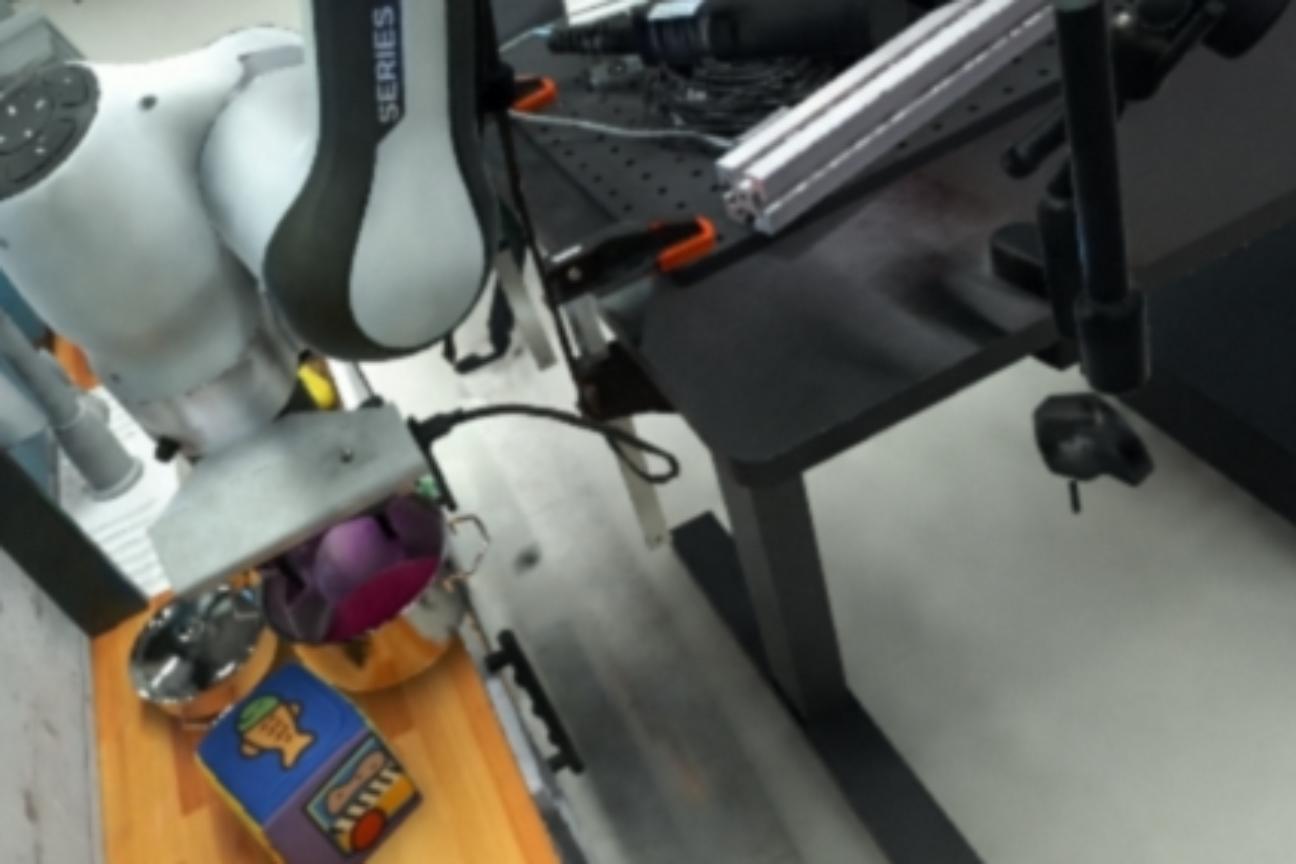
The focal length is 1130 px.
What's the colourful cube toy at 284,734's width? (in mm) Around 78mm.
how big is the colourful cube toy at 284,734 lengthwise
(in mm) Around 111mm.
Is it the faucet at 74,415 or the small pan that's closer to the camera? The small pan.
